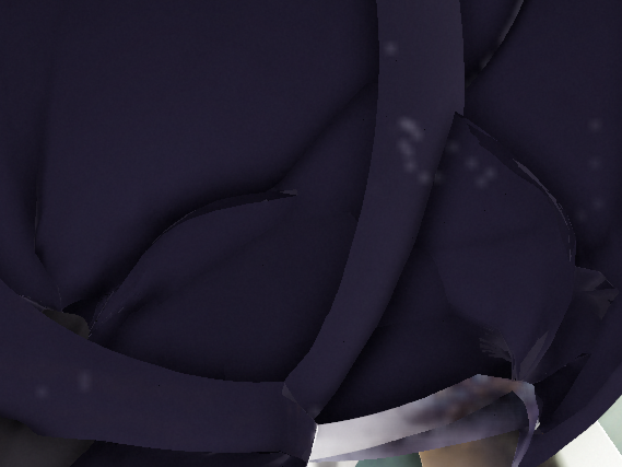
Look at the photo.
distance from camera to point [401, 54]? I need it in millimetres. -> 18
How far into the scene is point [563, 339], counting from the camera? I need it in millimetres. -> 17
Depth of point [148, 219] from the viewer? I need it in millimetres. -> 40
Camera distance of point [618, 303]? I need it in millimetres. -> 16
